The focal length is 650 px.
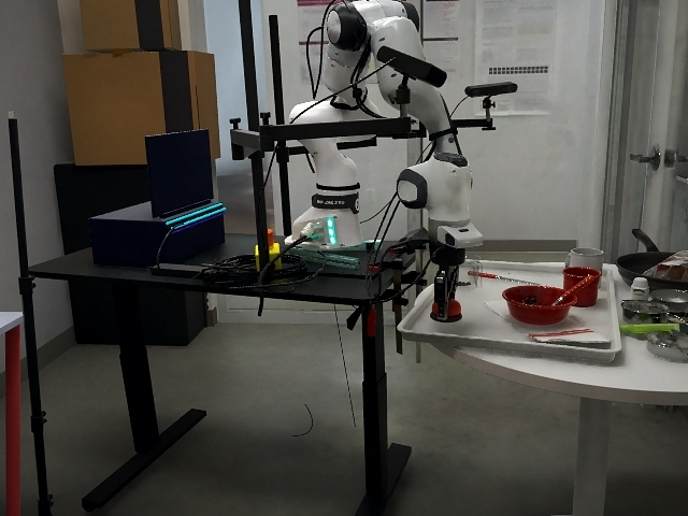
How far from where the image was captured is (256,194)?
5.253 feet

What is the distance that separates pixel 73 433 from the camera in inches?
99.51

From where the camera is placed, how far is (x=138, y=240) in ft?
5.944

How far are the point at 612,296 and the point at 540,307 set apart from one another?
28.4 cm

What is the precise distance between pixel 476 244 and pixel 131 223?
3.227 ft

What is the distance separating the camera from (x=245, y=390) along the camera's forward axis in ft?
9.379

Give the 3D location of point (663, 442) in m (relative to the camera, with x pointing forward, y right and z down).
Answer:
(2.355, 1.153, 0.665)

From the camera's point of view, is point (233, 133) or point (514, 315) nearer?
point (233, 133)

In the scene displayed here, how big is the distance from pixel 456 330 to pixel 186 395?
5.649 feet

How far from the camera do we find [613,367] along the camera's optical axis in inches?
49.33

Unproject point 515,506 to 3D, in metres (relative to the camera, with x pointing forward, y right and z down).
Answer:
(2.013, 0.528, 0.767)

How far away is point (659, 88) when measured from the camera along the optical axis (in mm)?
2401

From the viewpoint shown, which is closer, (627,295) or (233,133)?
(233,133)

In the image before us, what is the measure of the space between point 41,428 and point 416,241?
3.304ft

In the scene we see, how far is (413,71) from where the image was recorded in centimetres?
109.3

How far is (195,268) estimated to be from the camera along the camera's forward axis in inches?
68.16

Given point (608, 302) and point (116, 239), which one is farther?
point (116, 239)

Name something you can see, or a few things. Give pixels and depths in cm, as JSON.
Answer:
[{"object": "silver metal container", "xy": [654, 349], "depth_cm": 129.6}, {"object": "white napkin", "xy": [575, 334], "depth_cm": 138.3}, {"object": "red bowl", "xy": [547, 318], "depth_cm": 142.6}]
